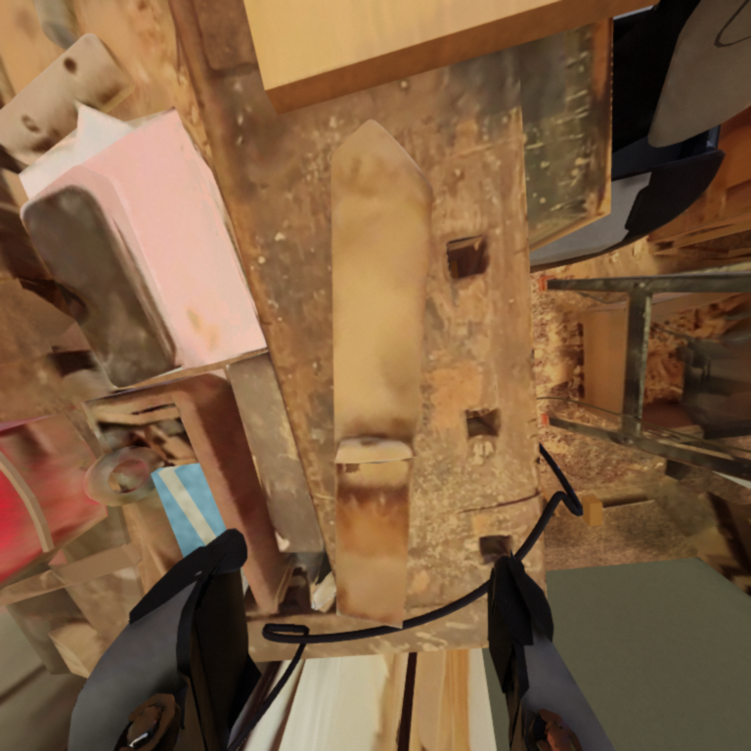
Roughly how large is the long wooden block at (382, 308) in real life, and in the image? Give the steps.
Actual size ≈ 33.4 cm
Opposite edges: (382, 126), (382, 624)
Size in pixels = 624 − 126 = 498 px
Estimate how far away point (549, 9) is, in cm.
13.9
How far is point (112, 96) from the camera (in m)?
0.208
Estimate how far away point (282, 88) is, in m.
0.153
